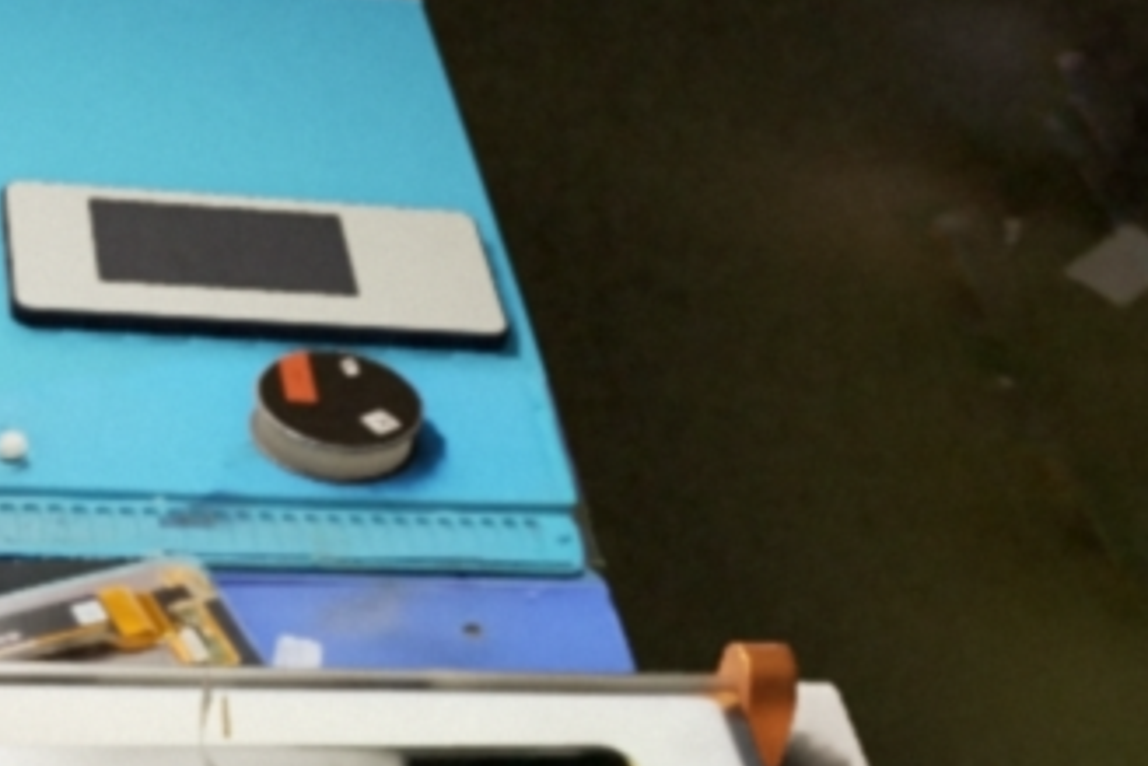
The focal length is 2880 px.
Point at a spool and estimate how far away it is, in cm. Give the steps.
Pixel: (313, 438)
Endpoints: (249, 417), (423, 417)
Size in the image = 423 − 249 = 174 px
Physical size ≈ 5.1 cm
Distance = focal length × physical size ÷ size in the image = 2880 × 5.1 ÷ 174 = 84.4 cm
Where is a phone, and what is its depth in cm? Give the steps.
Pixel: (131, 285)
Endpoints: (4, 254), (496, 281)
Size in the image = √((496 − 4)² + (281 − 254)²) = 493 px
Physical size ≈ 15.1 cm
Distance = focal length × physical size ÷ size in the image = 2880 × 15.1 ÷ 493 = 88.2 cm
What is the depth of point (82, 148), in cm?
93.6
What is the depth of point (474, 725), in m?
0.59
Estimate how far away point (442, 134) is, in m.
1.00
